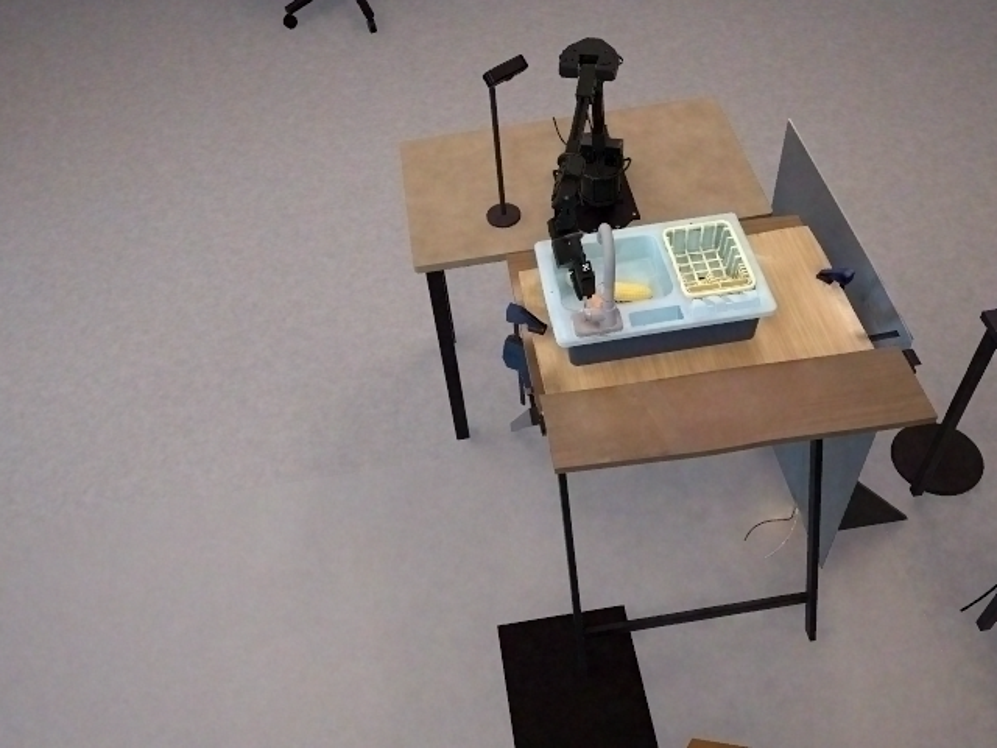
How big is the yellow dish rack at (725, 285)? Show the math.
Real size: about 13.8 cm
Edge pixels: (674, 272), (741, 247)
Apparent size = sqrt((741 - 674)^2 + (272 - 247)^2) = 72 px
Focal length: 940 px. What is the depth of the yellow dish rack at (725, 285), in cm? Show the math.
Distance from the camera = focal length * real size / apparent size = 940 * 13.8 / 72 = 180.2 cm
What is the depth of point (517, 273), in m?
1.863
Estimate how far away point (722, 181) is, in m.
2.079
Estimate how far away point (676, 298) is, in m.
1.656
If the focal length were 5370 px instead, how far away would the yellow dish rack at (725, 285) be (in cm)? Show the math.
Distance from the camera = focal length * real size / apparent size = 5370 * 13.8 / 72 = 1029.2 cm
